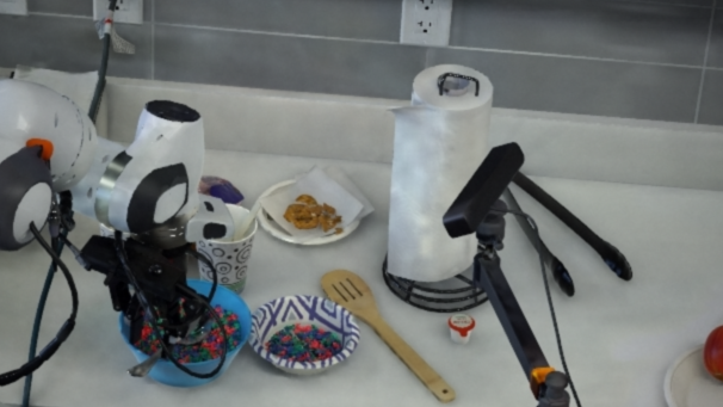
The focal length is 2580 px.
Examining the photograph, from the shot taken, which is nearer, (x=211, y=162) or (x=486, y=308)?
(x=486, y=308)

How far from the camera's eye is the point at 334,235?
3.659m

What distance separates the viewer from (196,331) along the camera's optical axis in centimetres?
346.3

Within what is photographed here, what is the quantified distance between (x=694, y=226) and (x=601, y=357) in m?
0.336

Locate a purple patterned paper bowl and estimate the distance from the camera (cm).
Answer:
(294, 306), 351.4 cm

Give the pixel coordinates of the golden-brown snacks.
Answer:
[304,208]

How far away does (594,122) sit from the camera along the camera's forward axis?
375.7 centimetres

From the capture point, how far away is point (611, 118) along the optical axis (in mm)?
3766

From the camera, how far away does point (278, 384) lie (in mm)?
3427

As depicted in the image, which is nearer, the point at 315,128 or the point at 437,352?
the point at 437,352

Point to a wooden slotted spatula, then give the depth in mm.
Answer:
(350,296), 3570 mm

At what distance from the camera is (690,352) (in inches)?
137.11

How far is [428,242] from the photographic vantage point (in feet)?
11.541

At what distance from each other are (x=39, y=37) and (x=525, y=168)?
29.01 inches

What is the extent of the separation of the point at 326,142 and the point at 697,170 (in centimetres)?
54.7

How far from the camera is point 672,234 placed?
372.5 cm

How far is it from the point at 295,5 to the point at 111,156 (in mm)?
683

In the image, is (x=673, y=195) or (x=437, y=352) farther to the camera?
(x=673, y=195)

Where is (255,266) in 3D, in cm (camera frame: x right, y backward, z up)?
(-14.8, -362.0, -8.9)

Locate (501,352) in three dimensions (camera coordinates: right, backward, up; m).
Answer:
(0.190, -3.501, -0.202)

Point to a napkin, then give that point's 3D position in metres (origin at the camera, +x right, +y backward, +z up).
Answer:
(344, 203), at (-0.025, -3.696, 0.000)
